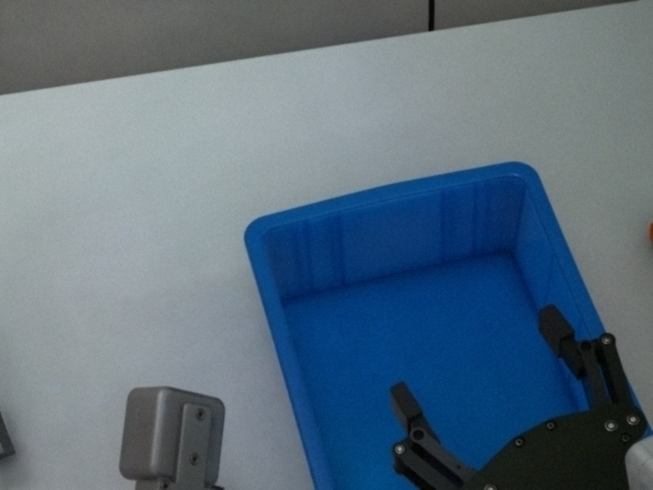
Camera-to-surface at x=432, y=131 range, in mm? Digits only. -> 1035
how far away is the surface at x=601, y=236 from the surface at x=162, y=121
Use mm. Digits only. -> 306
Depth estimate for the surface at x=527, y=24, please. Use mm. Digits only. -> 1094
